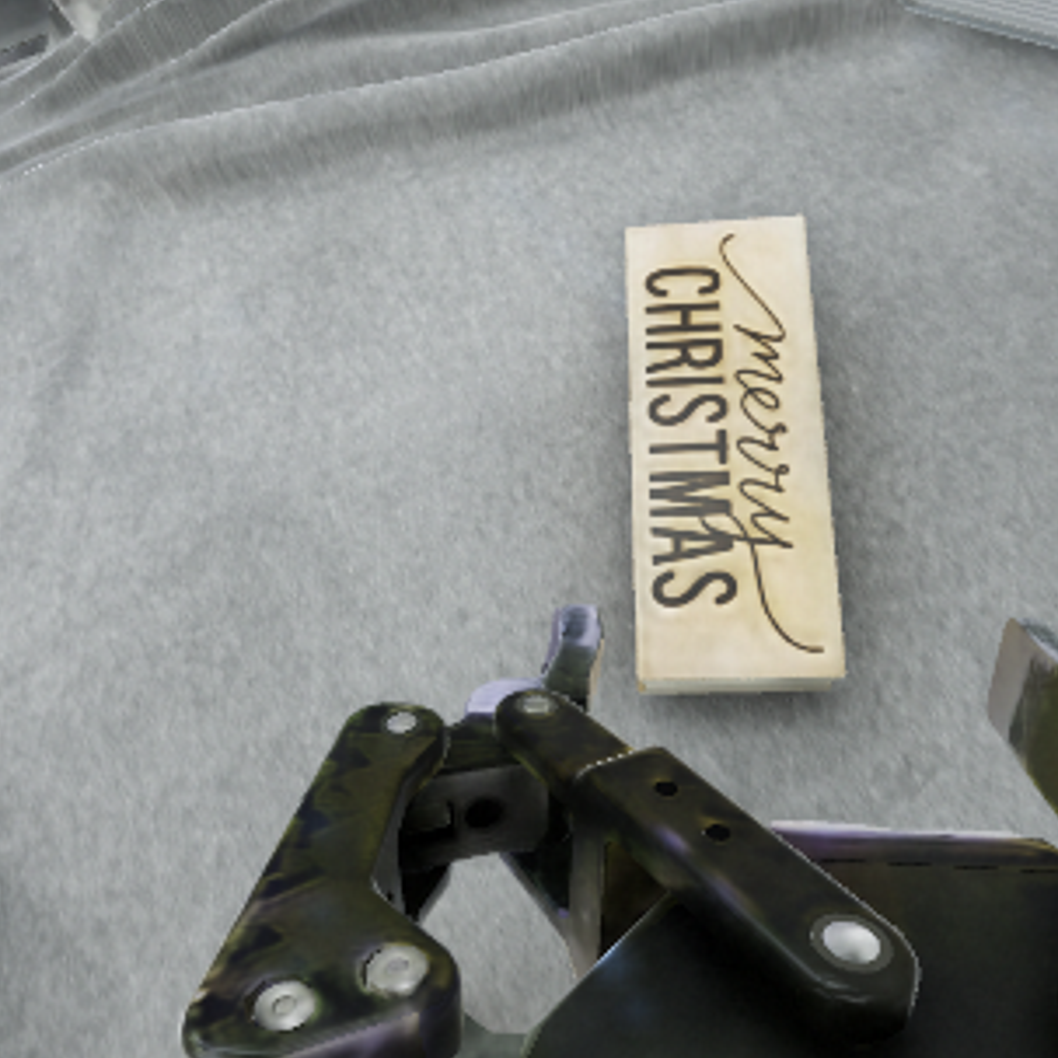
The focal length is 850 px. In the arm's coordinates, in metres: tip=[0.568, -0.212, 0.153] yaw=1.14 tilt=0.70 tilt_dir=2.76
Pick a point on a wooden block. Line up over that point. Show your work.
Wooden block: at (745, 396)
Going straight down, the gripper lands at: (747, 699)
Error right in the picture ≈ -0.003 m
Error up in the picture ≈ 0.078 m
Picture right, in the arm's axes = (cos(yaw), sin(yaw)) = (cos(1.14), sin(1.14)) = (0.418, 0.909)
Picture up, in the arm's axes = (-sin(yaw), cos(yaw)) = (-0.909, 0.418)
Move = error right × picture right + error up × picture up = -0.003 × (0.418, 0.909) + 0.078 × (-0.909, 0.418) = (-0.072, 0.030) m
Target = tip + move = (0.568, -0.212) + (-0.072, 0.030) = (0.496, -0.182) m
Distance to move = √((-0.072)² + 0.030²) = 0.078 m
Lined up to begin with (within 0.02 m)? 0.078 ≥ 0.02, so no
